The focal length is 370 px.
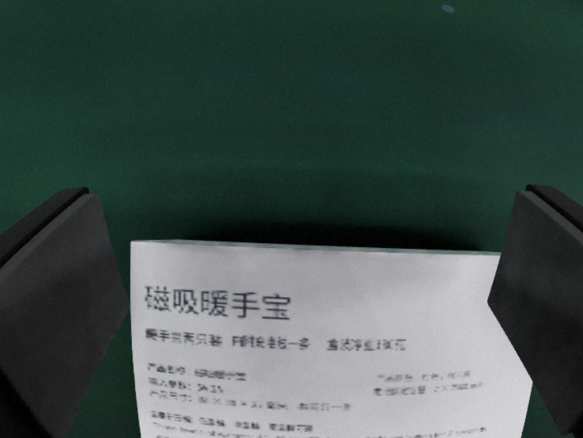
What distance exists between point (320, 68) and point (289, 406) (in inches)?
4.78

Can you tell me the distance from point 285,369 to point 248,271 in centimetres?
2.8

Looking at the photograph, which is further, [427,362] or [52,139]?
[52,139]

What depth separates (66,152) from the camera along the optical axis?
14.3cm

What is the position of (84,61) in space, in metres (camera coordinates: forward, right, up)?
(0.145, -0.097, 0.073)

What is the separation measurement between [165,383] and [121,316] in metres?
0.035

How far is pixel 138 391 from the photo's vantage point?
0.307 ft

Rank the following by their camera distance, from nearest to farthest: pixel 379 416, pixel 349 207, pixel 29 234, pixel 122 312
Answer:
pixel 29 234 → pixel 122 312 → pixel 379 416 → pixel 349 207

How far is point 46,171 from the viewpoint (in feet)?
0.468

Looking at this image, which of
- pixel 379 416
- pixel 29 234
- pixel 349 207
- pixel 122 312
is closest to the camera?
pixel 29 234

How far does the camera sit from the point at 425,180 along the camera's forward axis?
137 millimetres

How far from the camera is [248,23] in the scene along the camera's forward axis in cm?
14.3

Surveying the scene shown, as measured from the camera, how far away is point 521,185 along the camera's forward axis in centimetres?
13.6

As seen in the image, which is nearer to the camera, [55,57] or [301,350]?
[301,350]

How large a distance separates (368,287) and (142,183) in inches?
3.85

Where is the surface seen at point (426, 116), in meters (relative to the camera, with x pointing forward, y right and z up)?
(0.138, 0.053, 0.042)

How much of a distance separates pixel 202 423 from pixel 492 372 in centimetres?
8.5

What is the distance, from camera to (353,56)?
141 millimetres

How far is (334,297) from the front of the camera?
0.093 metres

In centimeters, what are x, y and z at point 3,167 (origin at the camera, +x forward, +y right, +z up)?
(14.4, -14.1, 2.7)

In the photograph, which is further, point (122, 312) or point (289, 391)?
point (289, 391)

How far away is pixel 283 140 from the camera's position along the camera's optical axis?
140mm
